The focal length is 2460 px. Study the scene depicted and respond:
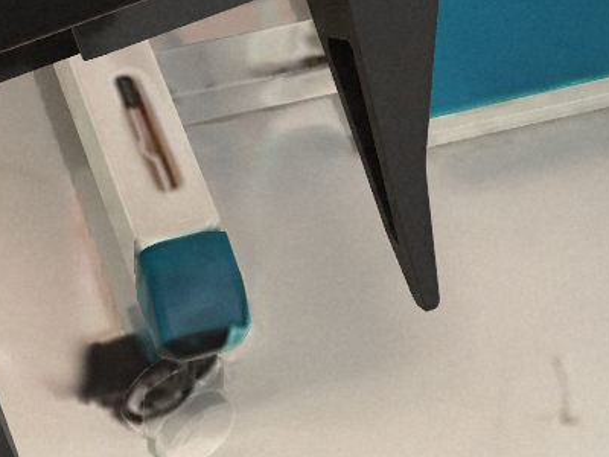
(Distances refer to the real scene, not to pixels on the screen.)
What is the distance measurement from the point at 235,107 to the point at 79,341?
17.2 centimetres

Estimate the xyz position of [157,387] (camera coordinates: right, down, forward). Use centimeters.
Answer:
(-8.2, 8.8, 137.6)

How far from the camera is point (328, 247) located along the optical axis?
151.1cm

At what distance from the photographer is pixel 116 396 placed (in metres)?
1.438

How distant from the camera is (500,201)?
1538mm

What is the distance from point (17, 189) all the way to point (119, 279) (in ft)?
0.309

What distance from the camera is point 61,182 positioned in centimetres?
153.4

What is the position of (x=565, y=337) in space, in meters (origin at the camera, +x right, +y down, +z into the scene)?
(0.157, 0.065, 1.476)

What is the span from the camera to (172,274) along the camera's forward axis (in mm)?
1342

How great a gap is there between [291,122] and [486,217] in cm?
14.2

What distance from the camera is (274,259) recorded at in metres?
1.503

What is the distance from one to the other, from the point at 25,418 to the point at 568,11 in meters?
0.416

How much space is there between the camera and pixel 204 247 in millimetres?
1352

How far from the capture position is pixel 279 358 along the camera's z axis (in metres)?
1.459

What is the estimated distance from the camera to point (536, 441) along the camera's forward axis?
56.30 inches

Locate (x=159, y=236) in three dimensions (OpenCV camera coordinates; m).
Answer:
(-0.080, 0.005, 1.358)
